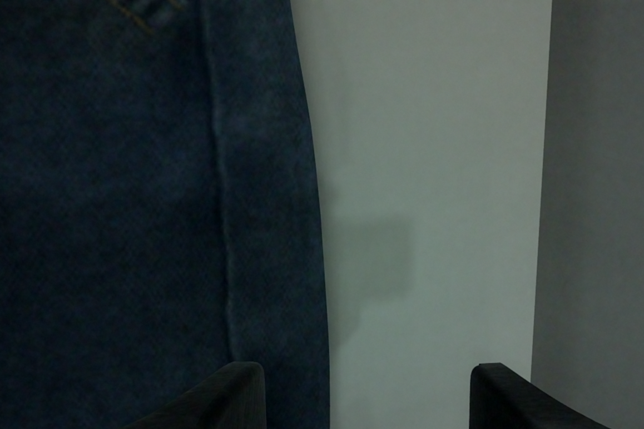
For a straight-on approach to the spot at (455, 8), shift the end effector 2 centimetres to the right and 7 centimetres up.
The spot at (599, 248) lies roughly 17 centimetres from the fingertips.
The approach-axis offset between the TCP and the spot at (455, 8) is 7 centimetres.
